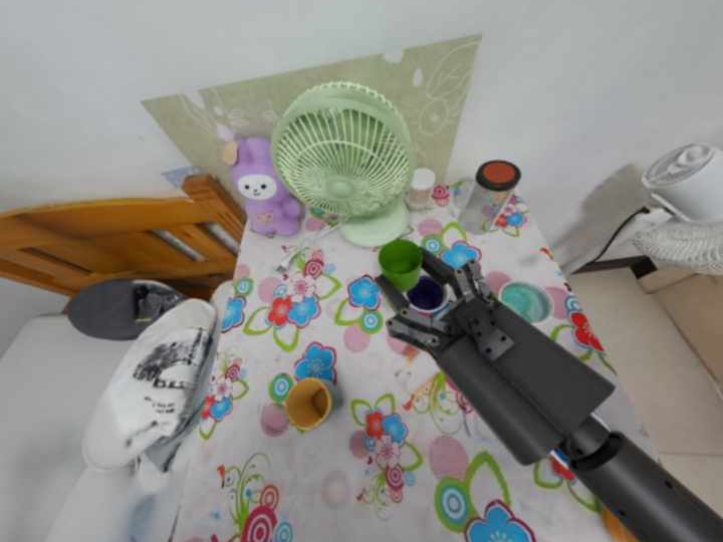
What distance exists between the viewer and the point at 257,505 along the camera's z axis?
33.9 centimetres

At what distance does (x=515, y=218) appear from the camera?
0.55 metres

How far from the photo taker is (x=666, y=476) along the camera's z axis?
14.7 cm

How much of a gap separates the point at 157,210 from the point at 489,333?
80.1cm

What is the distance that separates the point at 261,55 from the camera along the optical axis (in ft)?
1.24

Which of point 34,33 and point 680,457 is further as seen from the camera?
point 680,457

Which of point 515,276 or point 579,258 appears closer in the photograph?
point 515,276

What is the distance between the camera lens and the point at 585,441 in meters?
0.16

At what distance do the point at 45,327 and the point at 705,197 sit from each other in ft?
6.31

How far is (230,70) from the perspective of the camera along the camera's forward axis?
39.1 centimetres

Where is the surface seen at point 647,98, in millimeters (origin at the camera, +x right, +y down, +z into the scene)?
(575, -345, 497)

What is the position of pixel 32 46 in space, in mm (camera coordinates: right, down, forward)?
(-521, -352, 347)

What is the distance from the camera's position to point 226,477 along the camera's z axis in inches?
14.19

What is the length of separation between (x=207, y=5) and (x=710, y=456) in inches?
73.77

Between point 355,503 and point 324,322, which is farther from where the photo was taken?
point 324,322

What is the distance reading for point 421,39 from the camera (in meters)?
0.38

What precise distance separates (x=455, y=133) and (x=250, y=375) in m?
0.67
